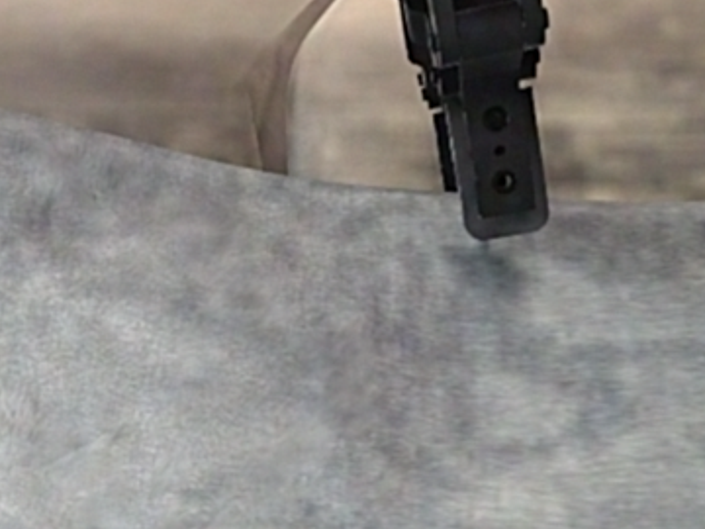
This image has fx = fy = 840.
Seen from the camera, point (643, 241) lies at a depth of 25.9 centimeters.
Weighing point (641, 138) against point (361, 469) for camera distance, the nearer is point (361, 469).
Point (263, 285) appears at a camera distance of 23.0 centimeters.
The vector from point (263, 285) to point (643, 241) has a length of 11.4 centimeters.
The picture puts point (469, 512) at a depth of 21.0 centimeters.
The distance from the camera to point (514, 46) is 20.2 centimeters.
